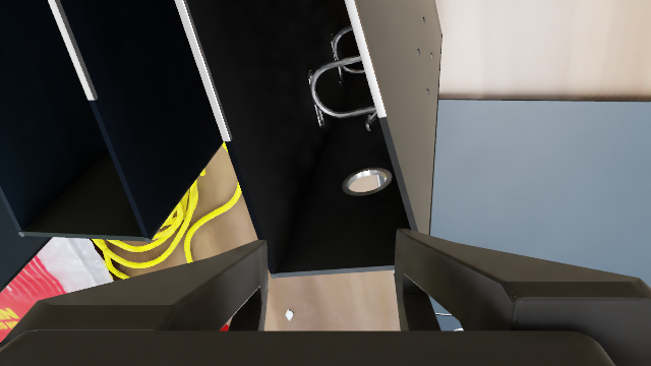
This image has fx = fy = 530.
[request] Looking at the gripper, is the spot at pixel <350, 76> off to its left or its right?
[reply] right
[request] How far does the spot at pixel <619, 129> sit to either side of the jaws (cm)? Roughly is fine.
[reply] right by 25 cm
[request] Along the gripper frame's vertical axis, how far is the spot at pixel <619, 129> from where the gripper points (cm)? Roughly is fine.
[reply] down by 6 cm
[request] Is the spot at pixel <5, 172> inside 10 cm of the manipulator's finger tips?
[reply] no
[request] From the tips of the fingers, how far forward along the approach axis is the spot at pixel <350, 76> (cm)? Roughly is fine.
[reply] 28 cm
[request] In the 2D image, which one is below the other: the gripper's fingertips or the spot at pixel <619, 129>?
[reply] the gripper's fingertips
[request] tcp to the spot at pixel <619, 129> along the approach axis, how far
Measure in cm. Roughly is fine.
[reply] 32 cm
